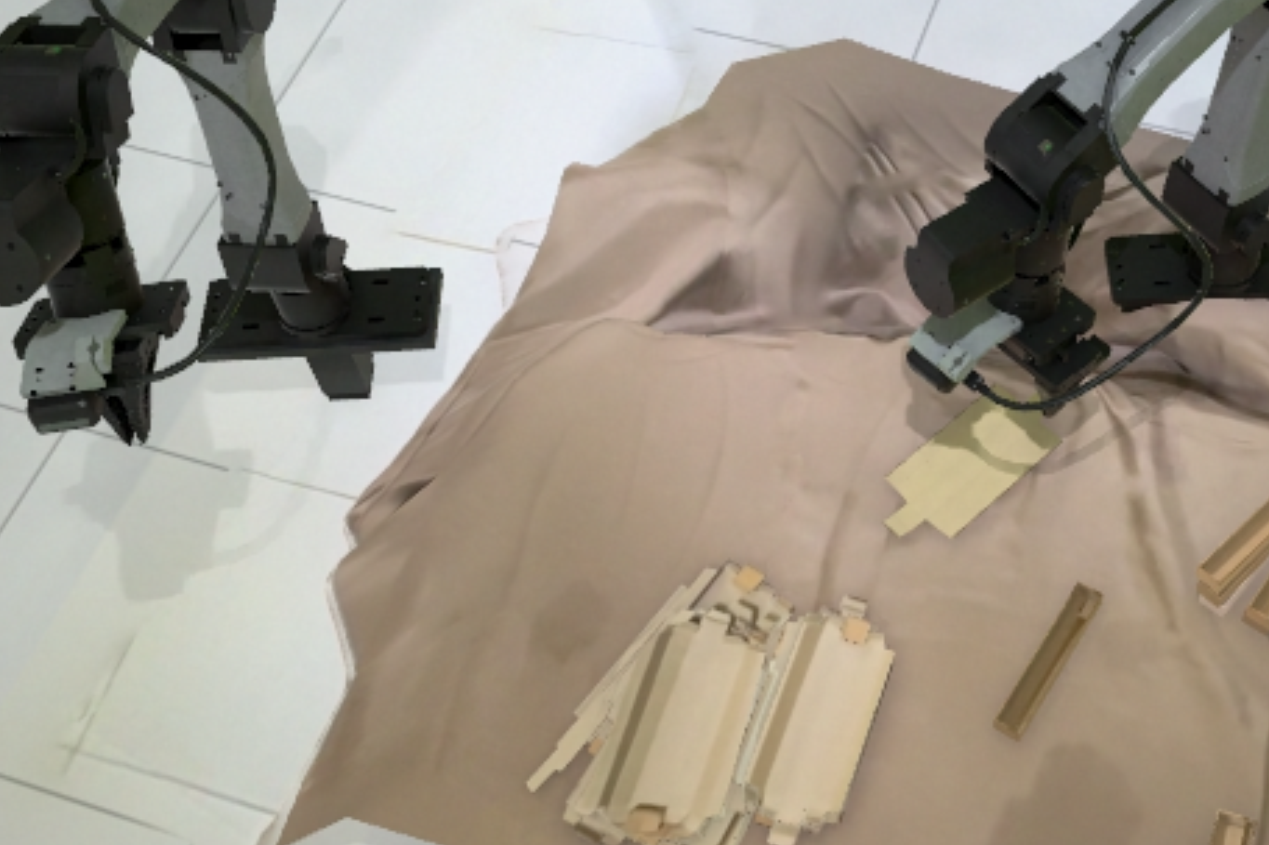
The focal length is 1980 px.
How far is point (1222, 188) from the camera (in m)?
1.60
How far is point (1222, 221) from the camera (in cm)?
161.0
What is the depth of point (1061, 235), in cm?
143.1
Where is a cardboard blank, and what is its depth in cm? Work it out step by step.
Pixel: (843, 690)
Edge pixels: (781, 822), (858, 616)
Apparent span = √((858 − 781)² + (822 − 616)²) = 220 px
Actual span ≈ 16.9 cm
Distance from the camera = focal length × actual span / apparent span = 1980 × 16.9 / 220 = 152.1 cm
